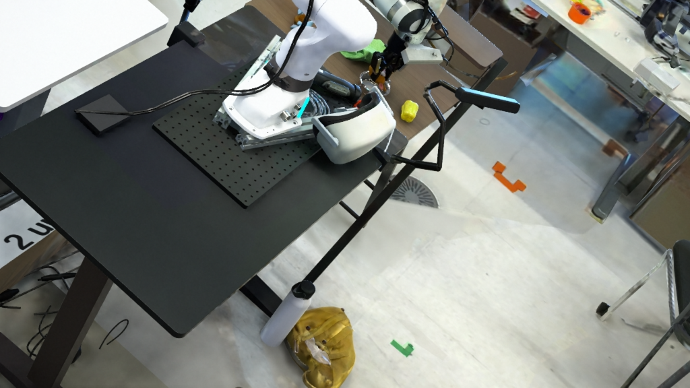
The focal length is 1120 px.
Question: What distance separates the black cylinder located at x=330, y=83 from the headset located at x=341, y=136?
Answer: Best guess: 0.27 m.

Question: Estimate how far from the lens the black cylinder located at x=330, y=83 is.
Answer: 3.02 m from the camera.

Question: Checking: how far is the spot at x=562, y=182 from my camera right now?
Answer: Roughly 4.74 m.

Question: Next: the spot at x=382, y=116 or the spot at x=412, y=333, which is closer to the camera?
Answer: The spot at x=382, y=116 is the nearer one.

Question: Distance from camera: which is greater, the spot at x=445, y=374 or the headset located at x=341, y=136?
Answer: It would be the spot at x=445, y=374.

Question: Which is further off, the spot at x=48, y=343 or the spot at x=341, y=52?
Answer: The spot at x=341, y=52 is the more distant one.

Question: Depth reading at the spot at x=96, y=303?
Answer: It's about 2.64 m away.

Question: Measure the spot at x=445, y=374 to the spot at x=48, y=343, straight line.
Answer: 1.42 m

